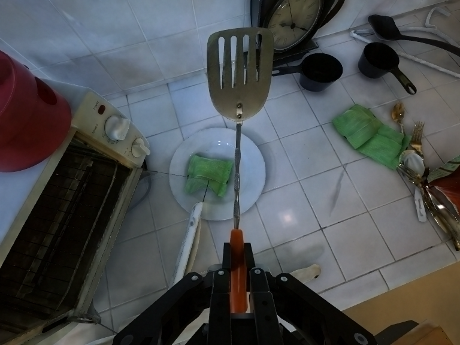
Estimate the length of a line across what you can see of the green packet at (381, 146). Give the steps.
Real size ~ 7.9 cm
Endpoints: (375, 159), (391, 128)
Size in the image = sqrt((391 - 375)**2 + (159 - 128)**2) = 35 px
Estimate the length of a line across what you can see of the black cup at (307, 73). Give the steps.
Real size ~ 8.3 cm
Endpoints: (303, 59), (314, 92)
Size in the image = sqrt((314 - 303)**2 + (92 - 59)**2) = 35 px
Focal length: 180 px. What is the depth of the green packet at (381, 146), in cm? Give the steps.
Distance from the camera = focal length * real size / size in the image = 180 * 7.9 / 35 = 40.6 cm
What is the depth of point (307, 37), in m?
0.457
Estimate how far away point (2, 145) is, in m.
0.175
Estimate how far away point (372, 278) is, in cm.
35.5
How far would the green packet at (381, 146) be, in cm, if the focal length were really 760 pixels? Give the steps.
Distance from the camera = focal length * real size / size in the image = 760 * 7.9 / 35 = 171.5 cm
